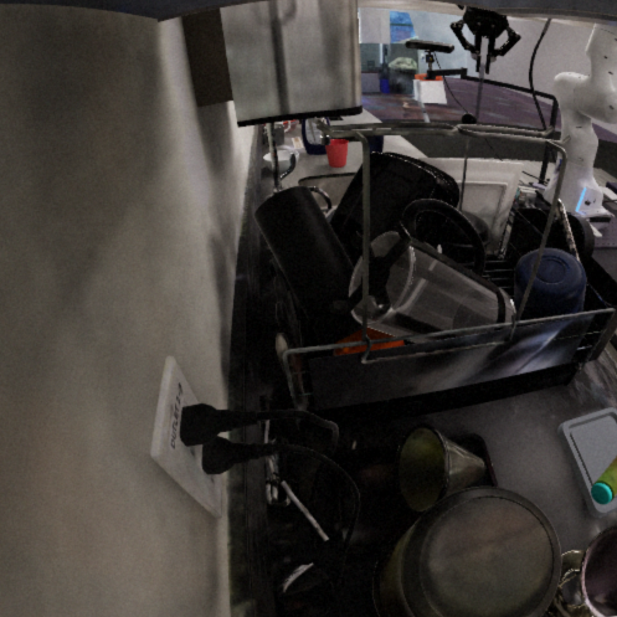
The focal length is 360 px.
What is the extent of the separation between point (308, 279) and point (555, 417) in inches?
15.46

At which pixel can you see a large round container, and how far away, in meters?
[443,580], 0.142 meters

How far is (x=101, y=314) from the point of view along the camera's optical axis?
5.74 inches

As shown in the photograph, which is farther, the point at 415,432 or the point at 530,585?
the point at 415,432

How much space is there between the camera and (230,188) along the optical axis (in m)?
0.58

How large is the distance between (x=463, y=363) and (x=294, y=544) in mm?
271

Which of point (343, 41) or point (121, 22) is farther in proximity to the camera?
point (343, 41)

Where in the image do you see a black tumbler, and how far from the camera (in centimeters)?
[313, 274], 38.4 centimeters

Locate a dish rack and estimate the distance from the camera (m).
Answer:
(433, 369), 0.361 m

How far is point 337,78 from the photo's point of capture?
354 millimetres

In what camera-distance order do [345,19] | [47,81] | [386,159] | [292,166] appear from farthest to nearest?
[292,166] → [386,159] → [345,19] → [47,81]

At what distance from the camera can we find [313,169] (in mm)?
1143

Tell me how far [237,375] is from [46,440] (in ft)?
0.99

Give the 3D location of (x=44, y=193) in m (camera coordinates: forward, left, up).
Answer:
(0.107, 0.099, 0.045)

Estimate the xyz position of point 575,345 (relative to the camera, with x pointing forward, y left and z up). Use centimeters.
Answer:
(36.4, -33.3, -4.2)

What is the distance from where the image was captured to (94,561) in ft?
0.31

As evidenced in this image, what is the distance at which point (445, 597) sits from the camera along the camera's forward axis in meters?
0.13

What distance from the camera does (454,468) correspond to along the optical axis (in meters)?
0.31

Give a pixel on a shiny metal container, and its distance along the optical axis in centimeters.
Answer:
(612, 553), 21.7 centimeters

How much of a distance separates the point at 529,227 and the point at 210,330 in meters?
0.50

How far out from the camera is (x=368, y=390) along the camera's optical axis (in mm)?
373
